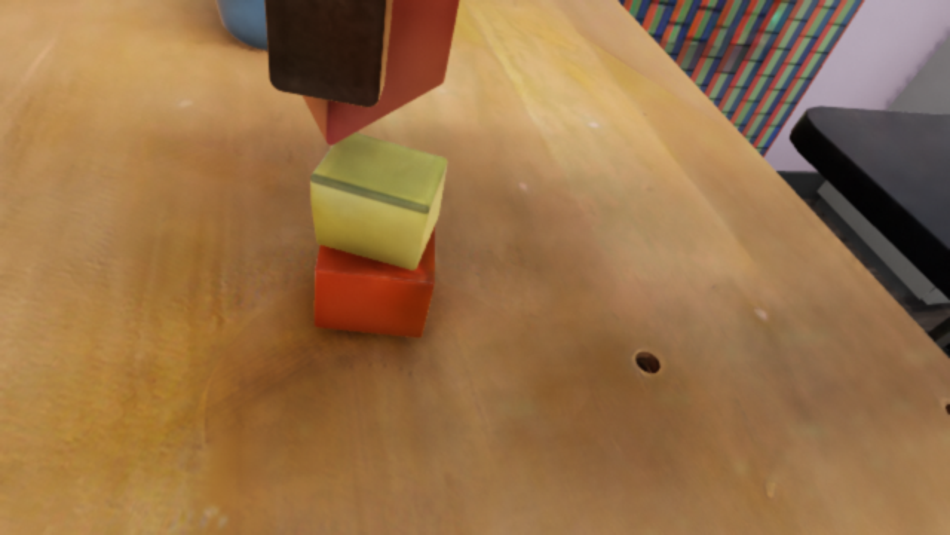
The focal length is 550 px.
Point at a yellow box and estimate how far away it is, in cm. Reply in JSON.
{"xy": [355, 198], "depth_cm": 15.2}
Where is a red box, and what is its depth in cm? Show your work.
Pixel: (345, 284)
Edge pixels: (314, 281), (434, 281)
Apparent size = 434 - 314 = 120 px
Real size: about 3.7 cm
Depth = focal length * real size / apparent size = 550 * 3.7 / 120 = 17.0 cm
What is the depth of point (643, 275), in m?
0.242
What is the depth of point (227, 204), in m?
0.218
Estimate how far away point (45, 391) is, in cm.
15.5
